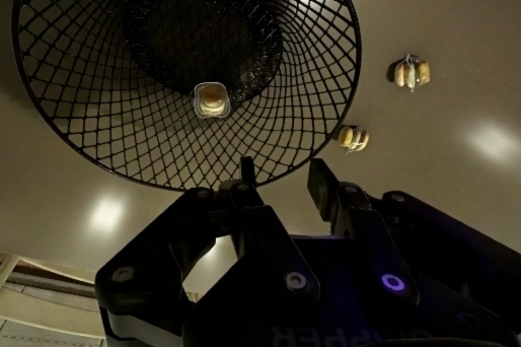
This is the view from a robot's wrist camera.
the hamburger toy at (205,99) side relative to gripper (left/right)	left
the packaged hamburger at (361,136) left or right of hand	right
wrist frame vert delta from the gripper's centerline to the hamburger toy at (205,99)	up: 1 inch
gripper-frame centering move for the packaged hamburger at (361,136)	right: 11.4 cm / down: 2.0 cm
